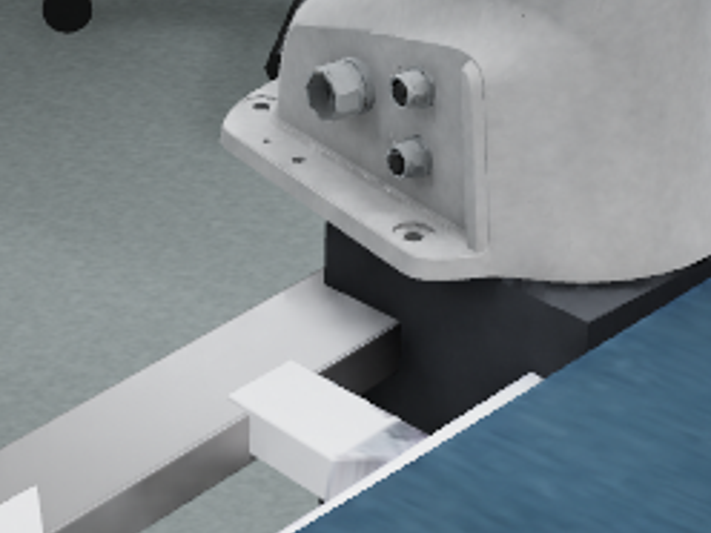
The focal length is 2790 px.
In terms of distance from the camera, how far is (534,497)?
0.942m

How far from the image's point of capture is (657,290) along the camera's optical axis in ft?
3.553

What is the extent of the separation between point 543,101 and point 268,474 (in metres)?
1.314

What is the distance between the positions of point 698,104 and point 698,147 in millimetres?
18

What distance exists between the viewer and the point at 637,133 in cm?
106.5

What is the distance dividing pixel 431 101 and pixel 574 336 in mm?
107

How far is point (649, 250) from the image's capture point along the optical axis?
3.546 ft

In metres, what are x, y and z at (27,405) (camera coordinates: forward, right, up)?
(2.428, -0.285, -0.121)

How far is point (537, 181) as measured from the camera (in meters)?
1.066

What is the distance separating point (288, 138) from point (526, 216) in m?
0.137

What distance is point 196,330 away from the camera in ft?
8.373

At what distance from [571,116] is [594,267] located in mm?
62

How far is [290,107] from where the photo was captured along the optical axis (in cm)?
116.6

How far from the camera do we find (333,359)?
110.3cm

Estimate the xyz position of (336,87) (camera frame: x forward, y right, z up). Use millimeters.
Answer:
(1102, -7, 71)

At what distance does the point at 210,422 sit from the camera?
105.8 cm

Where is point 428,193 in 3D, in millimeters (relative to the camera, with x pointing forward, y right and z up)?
(1100, 29, 29)

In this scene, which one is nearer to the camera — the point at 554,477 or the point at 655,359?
the point at 554,477

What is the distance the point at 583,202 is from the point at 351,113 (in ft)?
0.342
